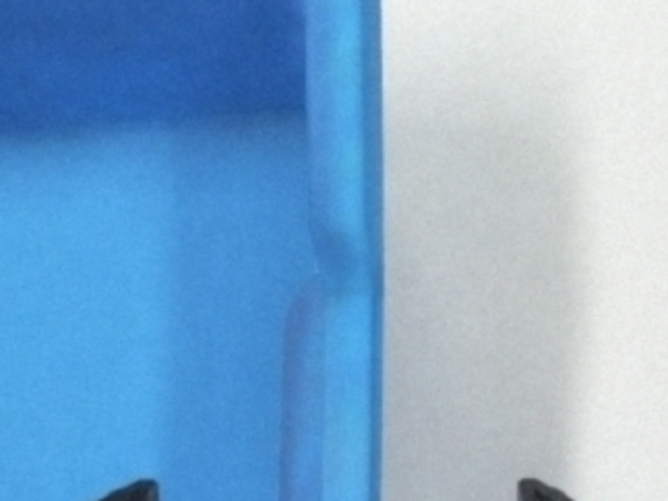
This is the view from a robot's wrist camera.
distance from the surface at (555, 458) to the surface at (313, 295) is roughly 8.4cm
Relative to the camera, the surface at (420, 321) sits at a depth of 27.2cm.
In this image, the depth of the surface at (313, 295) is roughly 20.8cm.
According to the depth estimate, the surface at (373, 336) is 20.4cm from the camera.
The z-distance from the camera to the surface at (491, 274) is 26.9cm.
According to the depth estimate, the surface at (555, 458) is 25.6cm from the camera.
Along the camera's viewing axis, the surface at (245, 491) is 27.3cm out.
